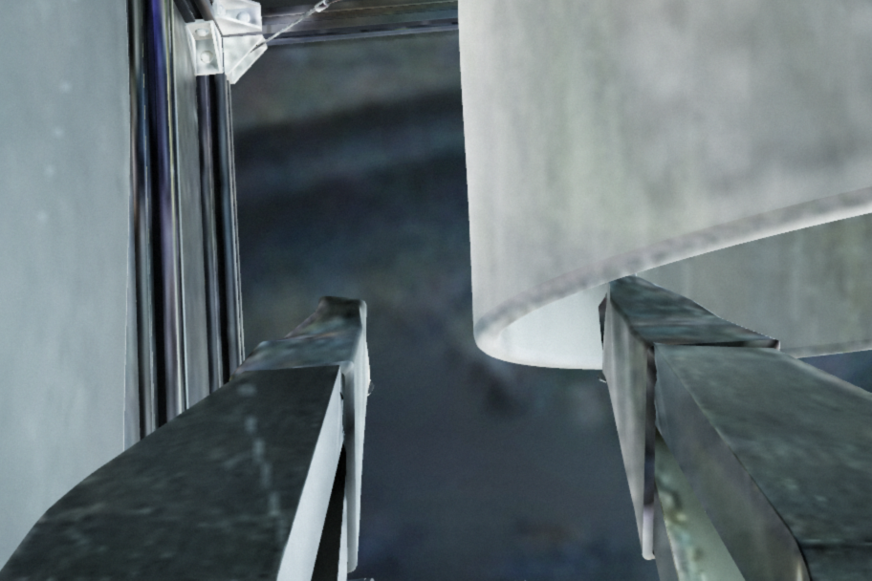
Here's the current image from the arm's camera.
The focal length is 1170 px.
Operator: How far forward, along the gripper's axis, is the spot at pixel 97,279 from the tips of the jaws (m)?
Robot: 0.291 m
Operator: In this image, is the spot at pixel 844,319 less than 0.04 m from the tips of the fingers? Reply YES or NO.
Robot: NO
Operator: lateral delta fingertips to the spot at pixel 97,279
Report lengths in m.
Robot: 0.154 m to the left
Operator: how much to nudge the hand left or right for the spot at pixel 538,355
Report lengths in m.
Robot: 0.009 m to the right
Operator: Along the gripper's pointing direction, how far is the fingertip plane from the spot at pixel 538,355 (m)?
Robot: 0.013 m
